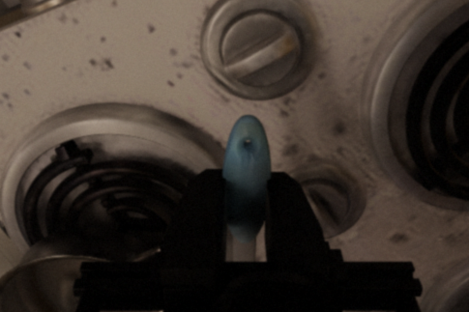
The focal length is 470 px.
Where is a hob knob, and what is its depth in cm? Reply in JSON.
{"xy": [262, 37], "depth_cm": 20.2}
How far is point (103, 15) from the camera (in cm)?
20.9
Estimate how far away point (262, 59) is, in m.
0.197
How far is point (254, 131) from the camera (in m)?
0.153
